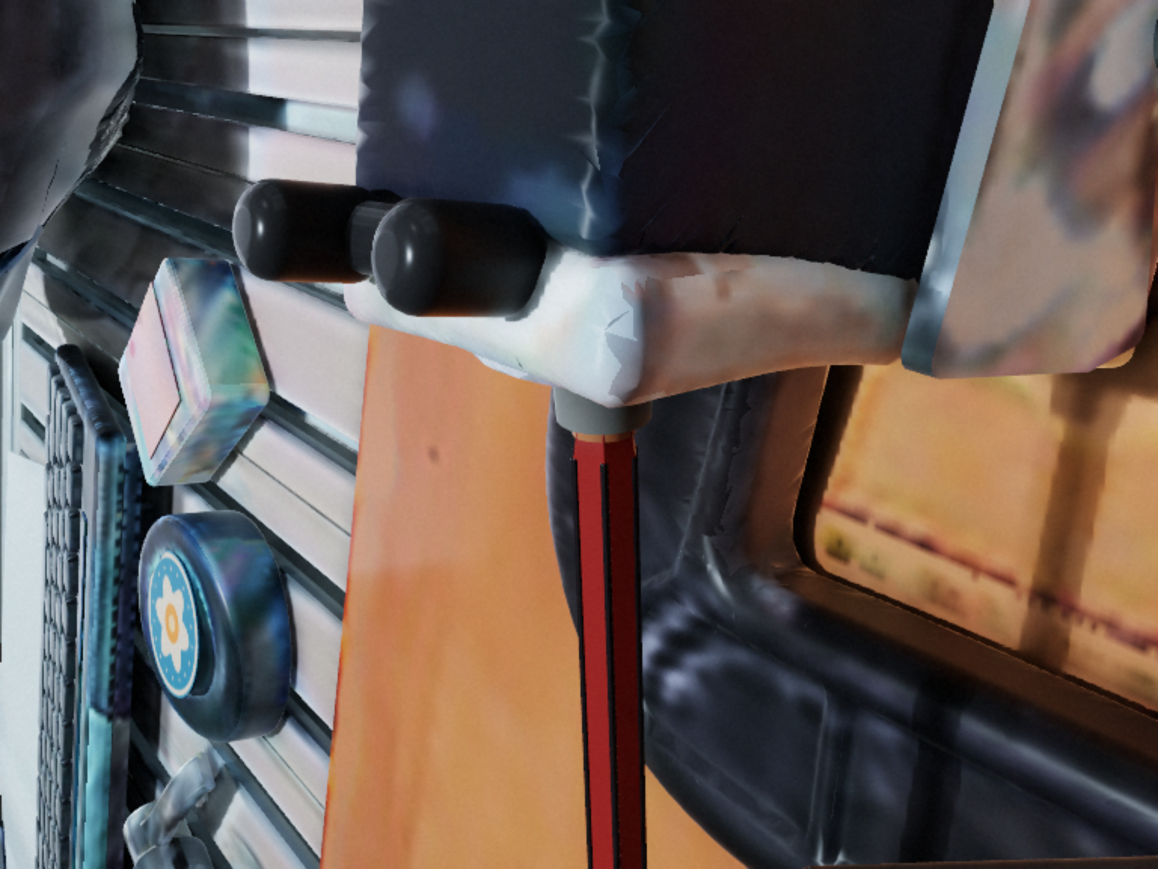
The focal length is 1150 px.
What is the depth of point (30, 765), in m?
0.659
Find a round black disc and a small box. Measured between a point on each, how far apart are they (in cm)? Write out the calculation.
Round black disc: pixel (184, 577), depth ≈ 36.6 cm
Small box: pixel (210, 343), depth ≈ 35.8 cm
Difference across the image ≈ 7.4 cm
Depth difference = 36.6 − 35.8 = 0.8 cm
Straight-line distance = √(difference across the image² + depth difference²) = √(7.4² + 0.8²) = 7.4 cm
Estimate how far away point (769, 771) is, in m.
0.176
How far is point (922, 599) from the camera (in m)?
0.171
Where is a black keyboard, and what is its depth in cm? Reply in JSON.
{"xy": [80, 829], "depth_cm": 47.2}
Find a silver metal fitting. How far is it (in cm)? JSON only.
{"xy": [169, 833], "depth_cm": 41.2}
